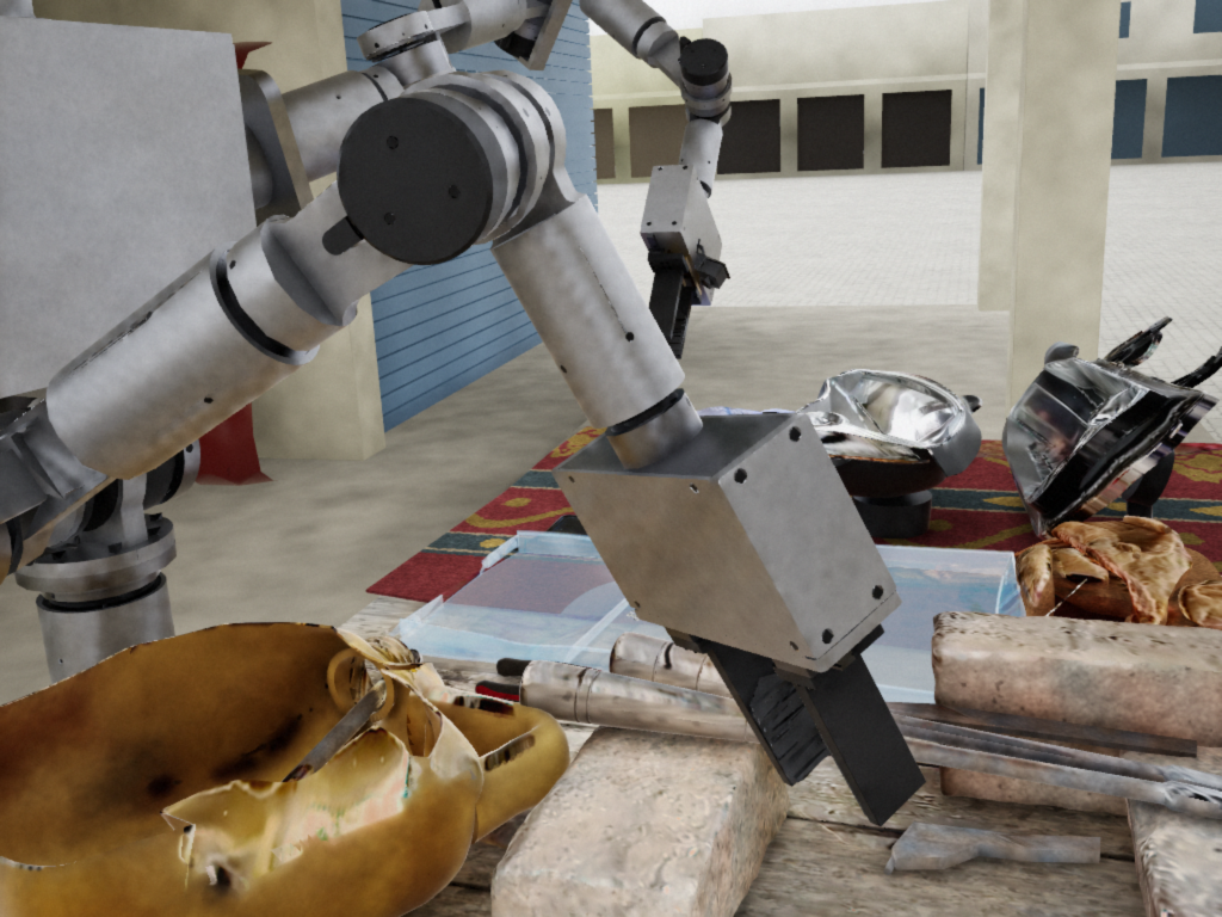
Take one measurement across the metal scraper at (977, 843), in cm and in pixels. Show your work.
Real size ~ 11.2 cm
Edges: (891, 848), (1090, 837)
Apparent size = sqrt((1090 - 891)**2 + (848 - 837)**2) = 199 px
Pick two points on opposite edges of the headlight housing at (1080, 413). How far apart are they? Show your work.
Real size ~ 16.8 cm
Edges: (1030, 385), (1172, 466)
Apparent size = sqrt((1172 - 1030)**2 + (466 - 385)**2) = 163 px
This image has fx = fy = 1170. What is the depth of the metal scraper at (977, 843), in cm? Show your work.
Distance = focal length * real size / apparent size = 1170 * 11.2 / 199 = 65.8 cm
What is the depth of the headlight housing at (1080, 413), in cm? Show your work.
Distance = focal length * real size / apparent size = 1170 * 16.8 / 163 = 120.6 cm
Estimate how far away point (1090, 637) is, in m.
0.681
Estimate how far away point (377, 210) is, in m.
0.363
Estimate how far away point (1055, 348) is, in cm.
121.2
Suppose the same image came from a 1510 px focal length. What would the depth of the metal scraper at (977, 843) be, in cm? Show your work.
Distance = focal length * real size / apparent size = 1510 * 11.2 / 199 = 85.0 cm
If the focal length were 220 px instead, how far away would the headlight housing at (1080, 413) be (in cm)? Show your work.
Distance = focal length * real size / apparent size = 220 * 16.8 / 163 = 22.7 cm
